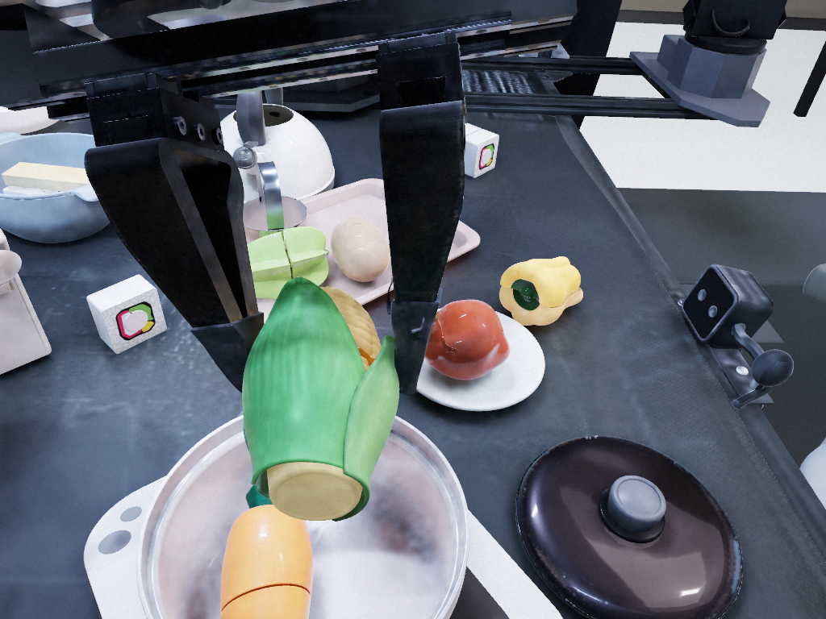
Out of the dark pot lid and the red toy fruit, the one further from the camera is the red toy fruit.
A ruler laid along the corn would read about 6.6 cm.
The Euclidean distance from the dark pot lid at (607,541) to the white sushi slice at (127,317) measures 31.5 cm.
A grasp on the corn requires a jaw opening of about 4.2 cm.
